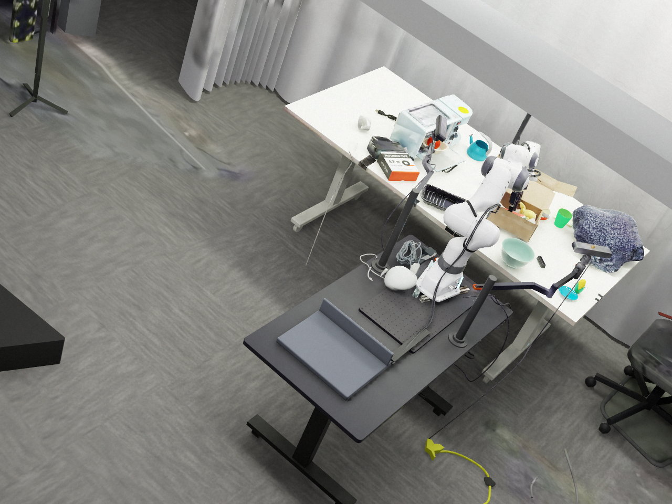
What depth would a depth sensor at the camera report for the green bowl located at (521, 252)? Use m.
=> 4.71
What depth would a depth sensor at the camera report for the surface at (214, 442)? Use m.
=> 4.35
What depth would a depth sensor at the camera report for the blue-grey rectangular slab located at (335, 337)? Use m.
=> 3.98
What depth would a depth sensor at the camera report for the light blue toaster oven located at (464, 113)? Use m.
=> 5.21
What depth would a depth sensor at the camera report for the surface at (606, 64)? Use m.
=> 5.20
